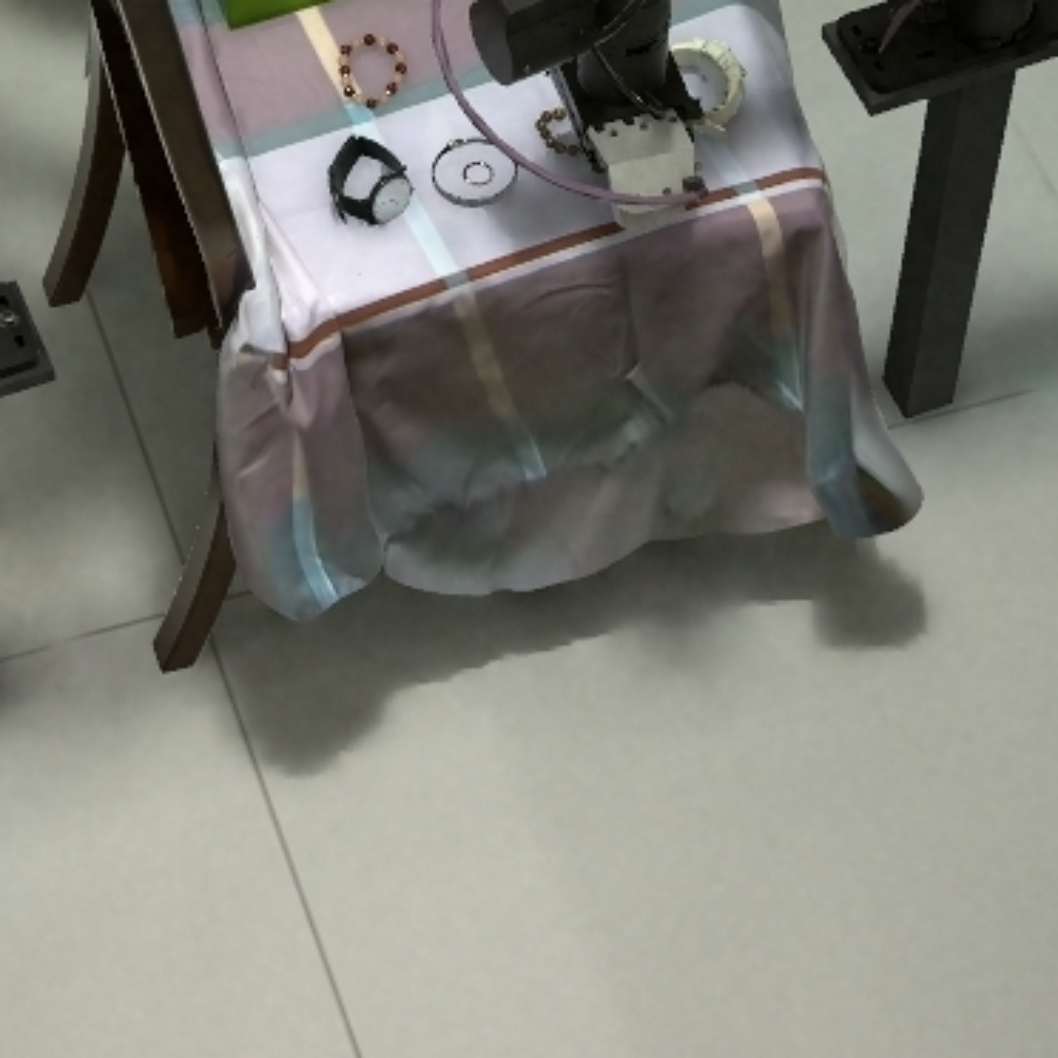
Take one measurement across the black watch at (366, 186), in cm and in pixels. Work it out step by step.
Physical span ≈ 5.7 cm
Endpoints: (333, 164), (403, 211)
Span in the image = √((403 - 333)² + (211 - 164)²) = 84 px
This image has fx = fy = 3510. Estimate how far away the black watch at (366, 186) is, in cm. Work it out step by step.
Distance from the camera = focal length × physical span / span in the image = 3510 × 5.7 / 84 = 238.2 cm
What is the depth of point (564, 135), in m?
2.40
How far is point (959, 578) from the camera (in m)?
2.71
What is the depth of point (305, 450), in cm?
235.5
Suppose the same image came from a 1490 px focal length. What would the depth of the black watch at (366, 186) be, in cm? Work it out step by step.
Distance from the camera = focal length × physical span / span in the image = 1490 × 5.7 / 84 = 101.1 cm
